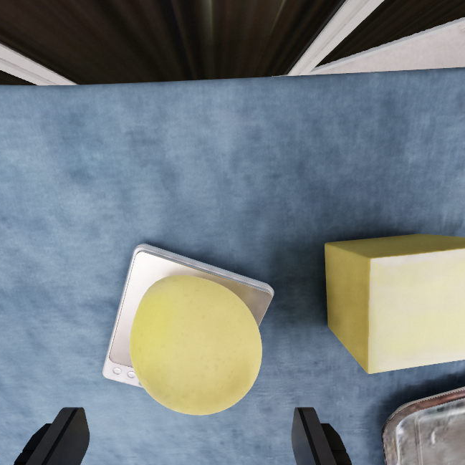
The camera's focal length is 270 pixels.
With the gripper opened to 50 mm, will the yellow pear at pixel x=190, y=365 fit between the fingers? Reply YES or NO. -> NO
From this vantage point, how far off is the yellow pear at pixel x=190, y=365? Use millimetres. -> 126 mm
